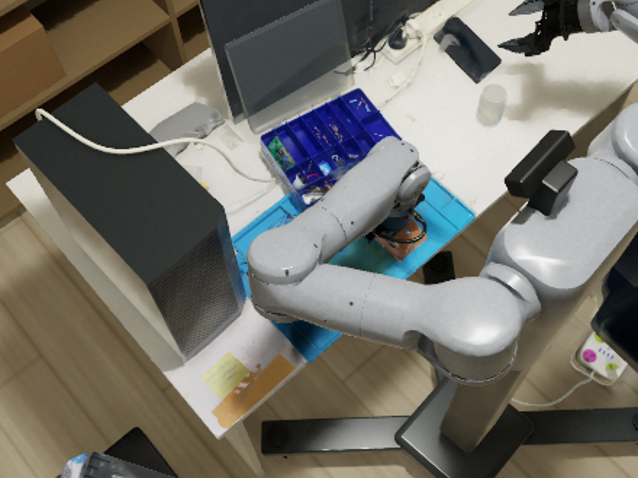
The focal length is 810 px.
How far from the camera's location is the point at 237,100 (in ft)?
5.58

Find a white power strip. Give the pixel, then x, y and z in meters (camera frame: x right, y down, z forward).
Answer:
(411, 32), at (0.209, -0.469, 1.815)

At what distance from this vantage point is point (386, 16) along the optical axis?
1.80 m

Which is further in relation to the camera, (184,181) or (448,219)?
(448,219)

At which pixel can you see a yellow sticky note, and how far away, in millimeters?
(232,367), 1503 millimeters

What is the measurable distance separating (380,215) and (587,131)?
4.168 ft

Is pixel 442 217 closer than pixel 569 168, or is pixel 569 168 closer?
pixel 569 168

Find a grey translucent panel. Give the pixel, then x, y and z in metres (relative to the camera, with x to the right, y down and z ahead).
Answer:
(276,61), at (-0.086, -0.357, 1.611)

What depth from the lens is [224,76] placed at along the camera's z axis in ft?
5.33

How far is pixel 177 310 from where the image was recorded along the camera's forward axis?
4.345ft

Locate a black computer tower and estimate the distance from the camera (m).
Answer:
(171, 220), 1.237 m

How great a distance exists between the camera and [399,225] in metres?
1.46

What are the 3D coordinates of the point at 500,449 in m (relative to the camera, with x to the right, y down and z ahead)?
(0.465, 0.539, 2.064)

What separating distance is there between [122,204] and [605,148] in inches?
28.82

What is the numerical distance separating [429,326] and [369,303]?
89mm

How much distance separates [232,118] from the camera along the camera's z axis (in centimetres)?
173.4

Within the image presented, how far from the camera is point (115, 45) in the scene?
2.34 metres

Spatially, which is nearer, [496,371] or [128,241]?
[496,371]

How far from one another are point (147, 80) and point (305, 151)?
1.26m

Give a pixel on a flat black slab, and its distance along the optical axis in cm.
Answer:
[471,45], 182.9 cm

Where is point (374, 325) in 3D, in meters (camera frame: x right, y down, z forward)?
(0.074, 0.115, 1.071)

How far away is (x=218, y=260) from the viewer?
1311 mm
